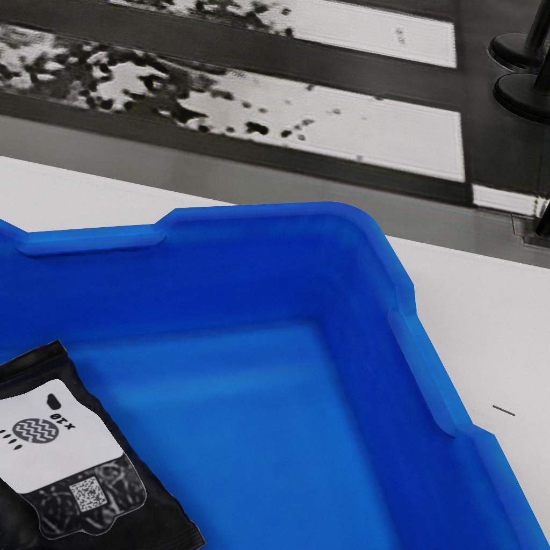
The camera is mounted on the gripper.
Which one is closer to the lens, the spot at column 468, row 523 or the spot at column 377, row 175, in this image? the spot at column 468, row 523
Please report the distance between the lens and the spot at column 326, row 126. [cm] 202.2 cm
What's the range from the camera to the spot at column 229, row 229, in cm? 36.9 cm
